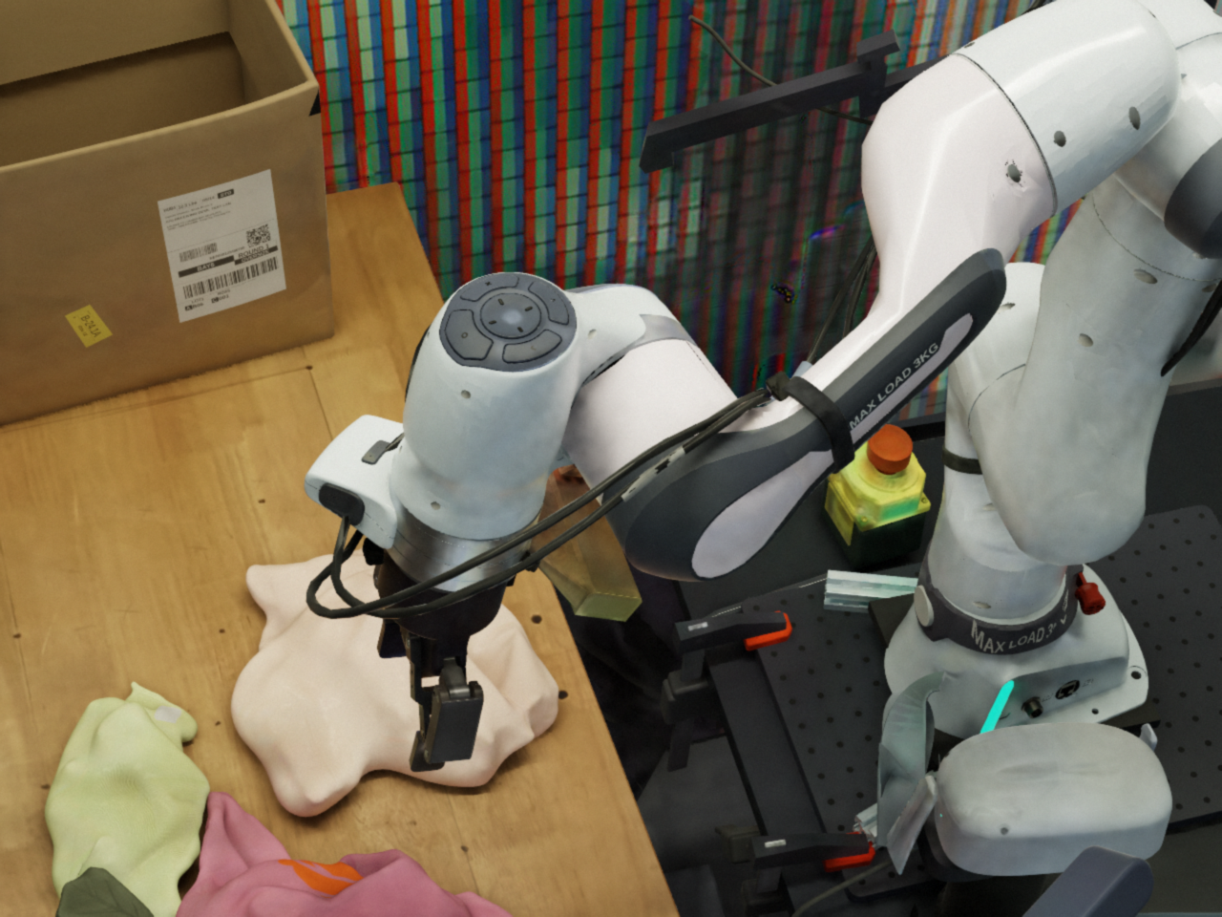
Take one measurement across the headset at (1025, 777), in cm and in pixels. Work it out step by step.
Physical size ≈ 22.8 cm
Opposite edges: (877, 775), (1167, 780)
Apparent size = √((1167 - 877)² + (780 - 775)²) = 290 px
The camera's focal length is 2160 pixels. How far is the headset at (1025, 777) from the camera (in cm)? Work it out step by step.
Distance from the camera = focal length × physical size / apparent size = 2160 × 22.8 / 290 = 169.8 cm
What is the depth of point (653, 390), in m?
1.163
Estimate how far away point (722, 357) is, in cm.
288.0
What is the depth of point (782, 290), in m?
2.818
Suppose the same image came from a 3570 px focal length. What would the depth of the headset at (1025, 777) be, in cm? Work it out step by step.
Distance from the camera = focal length × physical size / apparent size = 3570 × 22.8 / 290 = 280.7 cm
